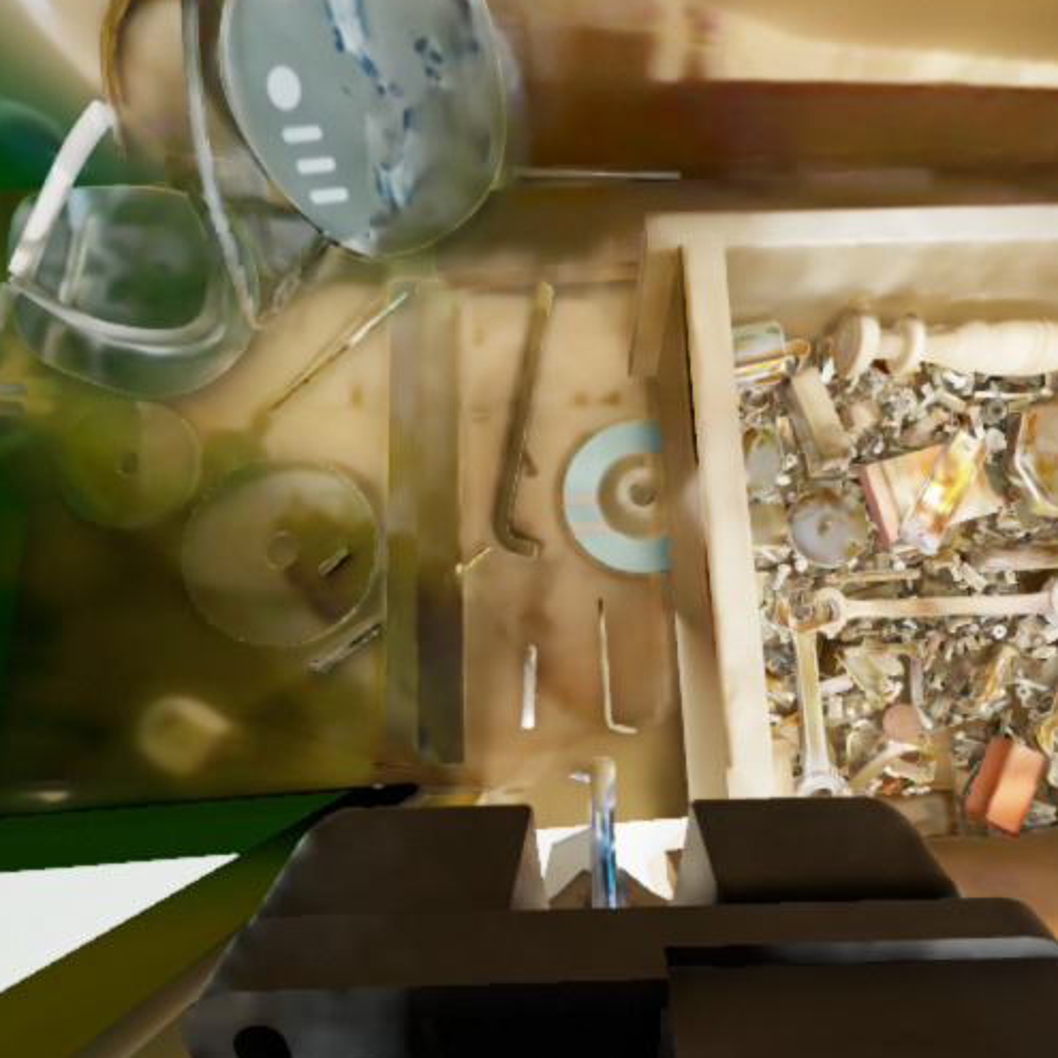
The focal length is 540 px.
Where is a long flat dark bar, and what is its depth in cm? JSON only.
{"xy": [439, 655], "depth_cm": 32.7}
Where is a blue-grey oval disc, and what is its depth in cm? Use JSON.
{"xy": [372, 86], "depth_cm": 26.7}
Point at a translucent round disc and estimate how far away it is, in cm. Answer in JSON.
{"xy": [225, 516], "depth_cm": 33.1}
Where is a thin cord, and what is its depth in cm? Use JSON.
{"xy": [214, 197], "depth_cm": 23.9}
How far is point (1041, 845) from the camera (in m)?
0.29
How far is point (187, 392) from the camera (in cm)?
33.7
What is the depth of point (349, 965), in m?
0.04
